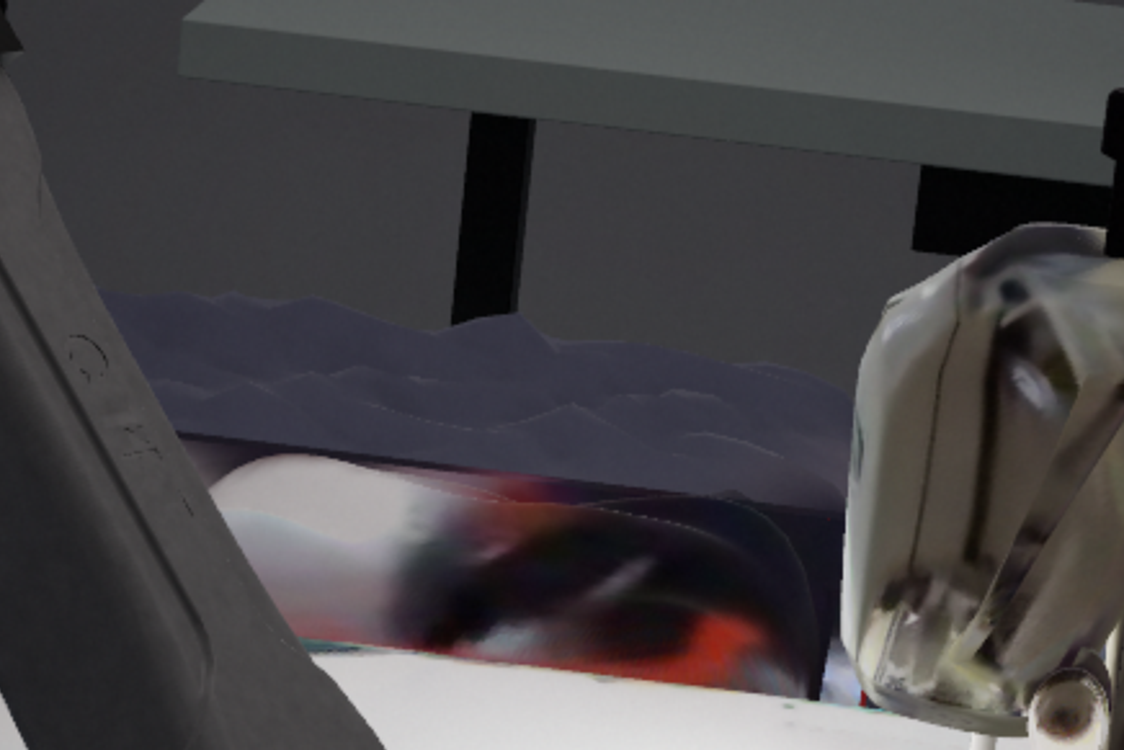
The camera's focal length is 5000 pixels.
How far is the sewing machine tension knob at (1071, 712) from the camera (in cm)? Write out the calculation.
Physical span ≈ 2.2 cm
Opposite edges: (1028, 712), (1110, 712)
Span in the image = 1110 − 1028 = 82 px
Depth = focal length × physical span ÷ span in the image = 5000 × 2.2 ÷ 82 = 134.1 cm
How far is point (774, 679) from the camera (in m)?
1.880
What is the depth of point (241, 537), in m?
1.914
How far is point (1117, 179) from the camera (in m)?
1.407
